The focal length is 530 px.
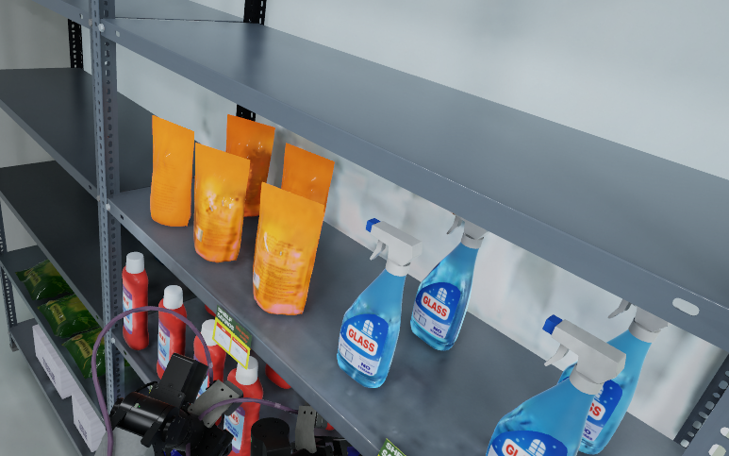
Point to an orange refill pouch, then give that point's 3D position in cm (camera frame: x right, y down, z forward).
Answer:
[277,264], at (-14.3, 6.0, 86.0)

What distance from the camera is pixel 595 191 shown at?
57.7 cm

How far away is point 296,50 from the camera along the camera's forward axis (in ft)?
3.305

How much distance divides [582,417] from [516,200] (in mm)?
256

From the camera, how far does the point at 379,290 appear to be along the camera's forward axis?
2.380ft

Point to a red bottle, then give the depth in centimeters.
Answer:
(134,294), 120.1 centimeters

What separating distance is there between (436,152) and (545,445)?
34.7 cm

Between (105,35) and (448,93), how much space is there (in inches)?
25.88

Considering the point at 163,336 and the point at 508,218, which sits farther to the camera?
the point at 163,336

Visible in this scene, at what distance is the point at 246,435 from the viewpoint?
1012 mm

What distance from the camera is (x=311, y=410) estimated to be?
0.856m

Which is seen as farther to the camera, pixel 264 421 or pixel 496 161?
pixel 264 421

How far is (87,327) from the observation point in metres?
1.790

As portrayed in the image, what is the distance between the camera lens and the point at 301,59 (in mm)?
941

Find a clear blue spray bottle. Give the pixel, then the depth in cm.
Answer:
[519,447], 63.6 cm

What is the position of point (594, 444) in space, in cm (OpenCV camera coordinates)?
(31.0, 29.2, 75.1)

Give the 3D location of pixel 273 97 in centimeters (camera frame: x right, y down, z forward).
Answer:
(-11.9, -17.1, 68.3)

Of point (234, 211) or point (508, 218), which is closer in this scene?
point (508, 218)

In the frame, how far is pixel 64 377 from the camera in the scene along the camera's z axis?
1970 mm

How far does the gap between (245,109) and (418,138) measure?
2.664 ft
